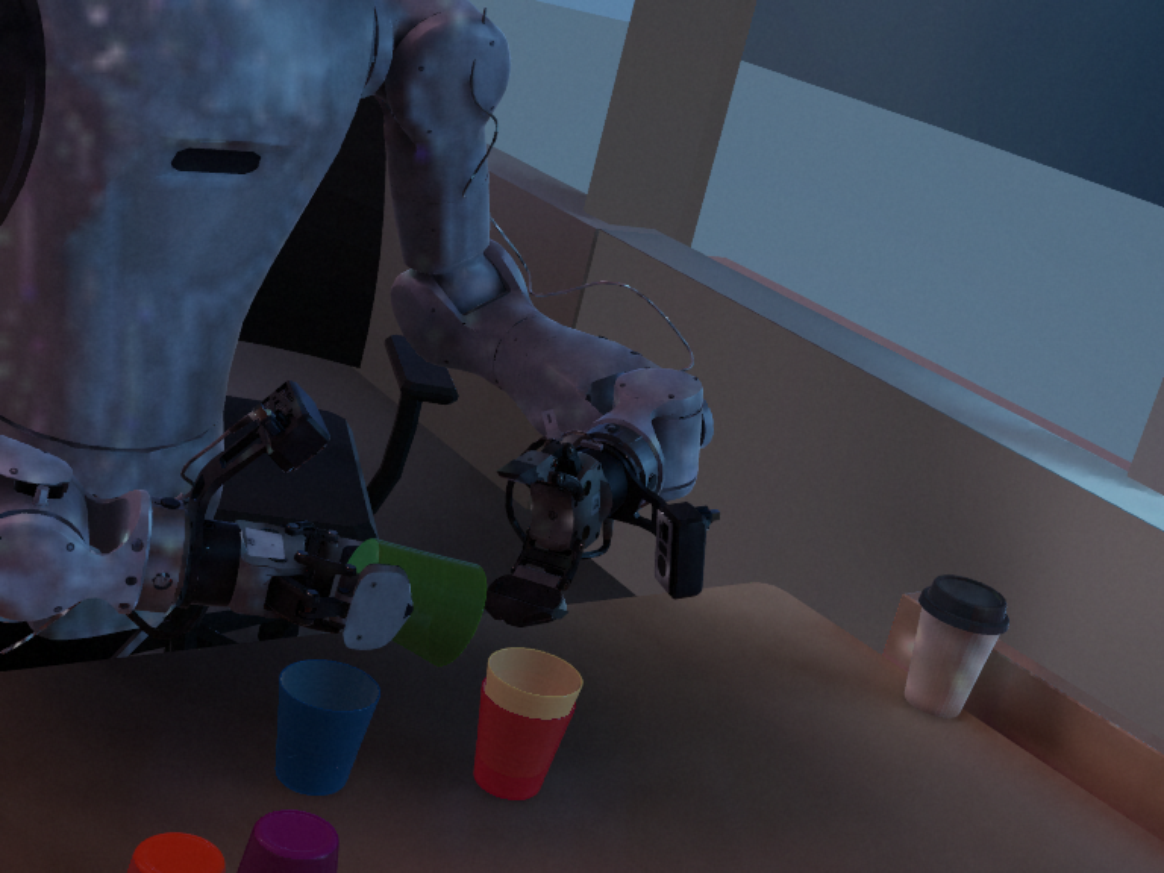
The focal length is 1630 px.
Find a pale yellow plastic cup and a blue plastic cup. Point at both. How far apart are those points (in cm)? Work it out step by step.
Pale yellow plastic cup: at (519, 693), depth ≈ 125.7 cm
Blue plastic cup: at (311, 722), depth ≈ 120.6 cm
Difference in the image plane ≈ 15.2 cm
Depth difference = 125.7 - 120.6 = 5.1 cm
Distance = sqrt(difference in the image plane^2 + depth difference^2) = sqrt(15.2^2 + 5.1^2) = 16.0 cm
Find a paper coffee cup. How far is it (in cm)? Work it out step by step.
Location: (949, 666)
Opposite edges: (912, 656), (975, 679)
Size in pixels = sqrt((975 - 912)^2 + (679 - 656)^2) = 67 px
Actual size ≈ 6.5 cm
Distance from the camera = focal length * actual size / size in pixels = 1630 * 6.5 / 67 = 158.1 cm
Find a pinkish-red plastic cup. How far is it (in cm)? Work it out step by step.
Location: (502, 734)
Opposite edges: (477, 733), (554, 754)
Size in pixels = sqrt((554 - 477)^2 + (754 - 733)^2) = 80 px
Actual size ≈ 6.4 cm
Distance from the camera = focal length * actual size / size in pixels = 1630 * 6.4 / 80 = 130.4 cm
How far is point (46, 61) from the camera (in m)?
1.129
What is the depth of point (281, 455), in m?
1.054
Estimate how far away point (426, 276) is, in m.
1.572
